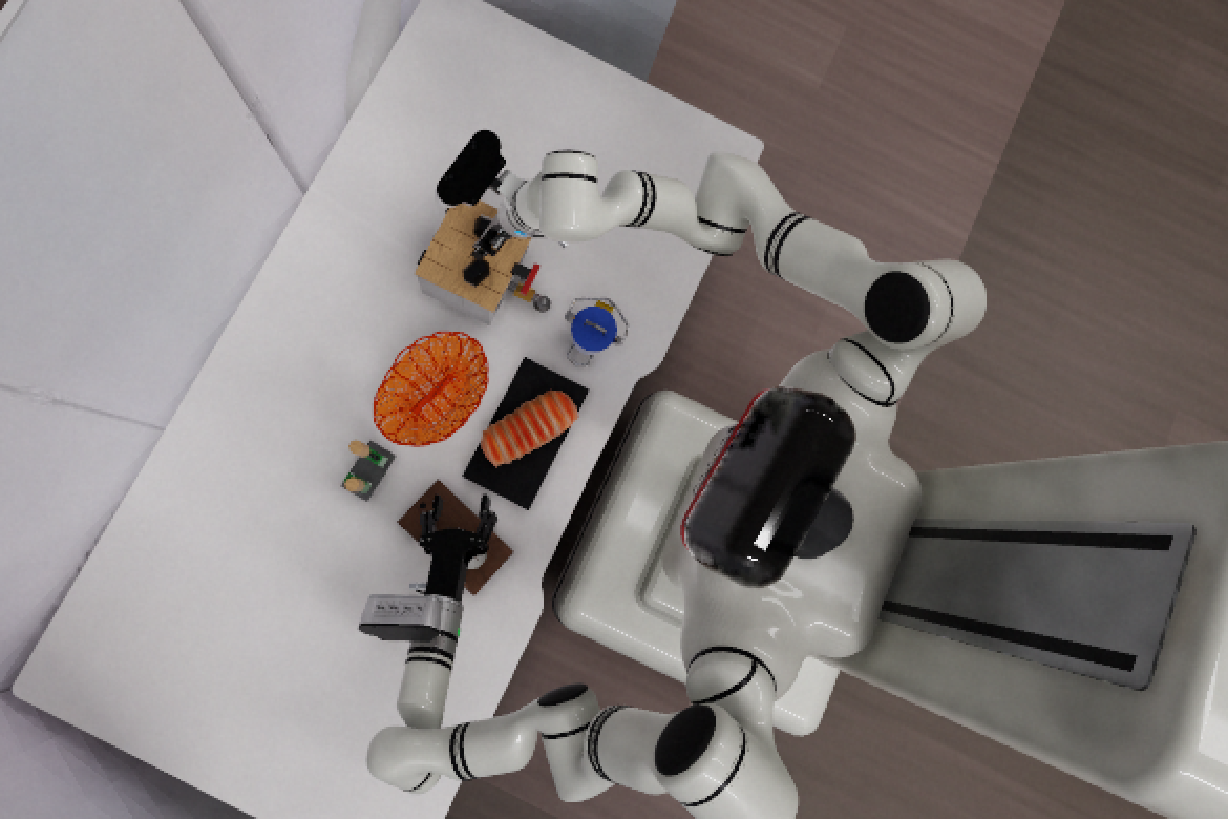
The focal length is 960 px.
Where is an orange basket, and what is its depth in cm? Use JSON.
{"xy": [456, 414], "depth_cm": 137.1}
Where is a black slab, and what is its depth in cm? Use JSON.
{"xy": [521, 475], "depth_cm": 138.1}
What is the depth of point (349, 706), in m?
1.30
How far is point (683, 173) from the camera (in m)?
1.50
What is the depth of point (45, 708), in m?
1.27
